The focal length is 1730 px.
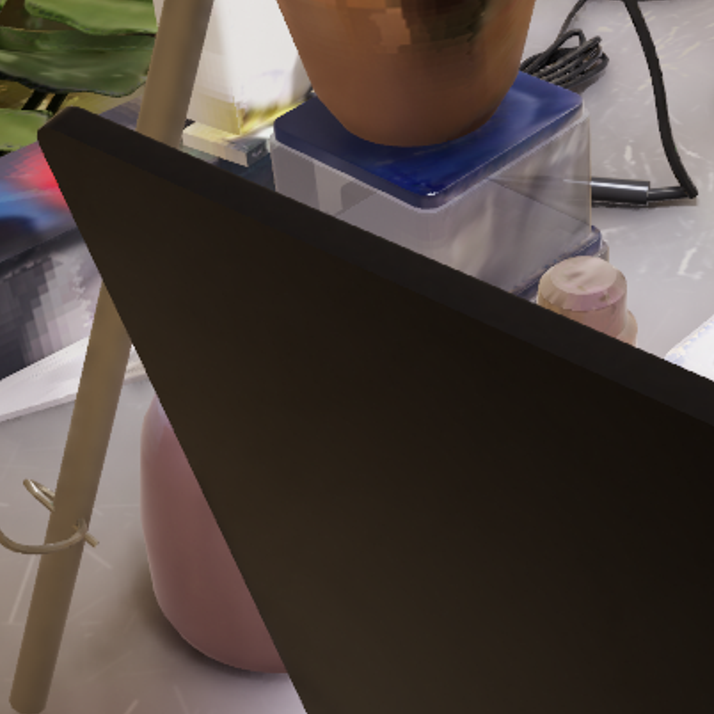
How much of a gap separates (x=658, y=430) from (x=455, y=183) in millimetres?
324

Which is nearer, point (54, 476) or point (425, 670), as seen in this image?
point (425, 670)

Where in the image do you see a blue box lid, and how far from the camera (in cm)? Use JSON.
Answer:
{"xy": [475, 157], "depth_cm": 52.4}

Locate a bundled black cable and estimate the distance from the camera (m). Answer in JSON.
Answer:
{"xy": [567, 73], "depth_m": 0.754}

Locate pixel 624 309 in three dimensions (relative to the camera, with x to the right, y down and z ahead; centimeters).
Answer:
(7.3, -1.3, 47.5)

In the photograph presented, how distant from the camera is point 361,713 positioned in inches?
13.67

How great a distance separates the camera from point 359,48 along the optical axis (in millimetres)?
498

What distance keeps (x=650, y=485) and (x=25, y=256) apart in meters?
0.438

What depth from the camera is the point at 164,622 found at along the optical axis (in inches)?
20.89

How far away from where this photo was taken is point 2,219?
63.0 cm

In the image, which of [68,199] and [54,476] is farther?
[54,476]

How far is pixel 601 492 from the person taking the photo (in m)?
0.215

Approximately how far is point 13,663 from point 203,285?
300 millimetres

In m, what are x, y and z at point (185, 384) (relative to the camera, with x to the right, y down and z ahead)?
(-0.028, 0.005, 0.287)

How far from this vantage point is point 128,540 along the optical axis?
56.1 centimetres

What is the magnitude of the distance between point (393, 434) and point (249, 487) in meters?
0.062

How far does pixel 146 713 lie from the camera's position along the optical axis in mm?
503

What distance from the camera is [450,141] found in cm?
53.2

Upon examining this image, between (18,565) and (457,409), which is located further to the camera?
(18,565)
